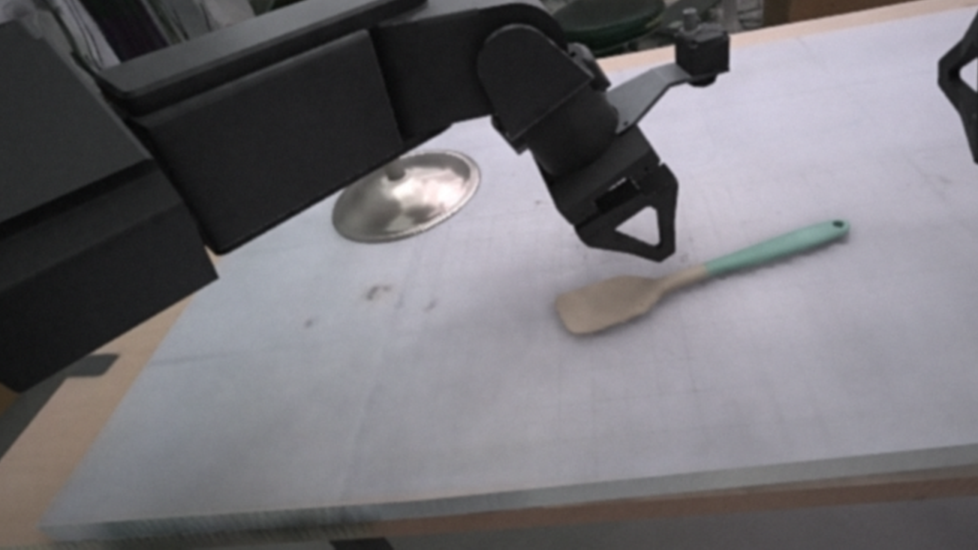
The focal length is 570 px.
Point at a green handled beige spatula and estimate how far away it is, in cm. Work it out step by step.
Position in the image: (620, 295)
Edges: (561, 318), (848, 222)
Size in the image = √((848 - 561)² + (318 - 222)²) = 303 px
Actual size ≈ 21.4 cm
Distance = focal length · actual size / size in the image = 570 · 21.4 / 303 = 40.3 cm
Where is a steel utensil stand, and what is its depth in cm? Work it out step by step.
Position in the image: (402, 213)
Edges: (340, 235), (474, 160)
Size in the image = √((474 - 340)² + (235 - 160)²) = 154 px
Actual size ≈ 14.9 cm
Distance = focal length · actual size / size in the image = 570 · 14.9 / 154 = 55.1 cm
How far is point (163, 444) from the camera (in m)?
0.379
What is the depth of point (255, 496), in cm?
33.5
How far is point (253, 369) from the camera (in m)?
0.417
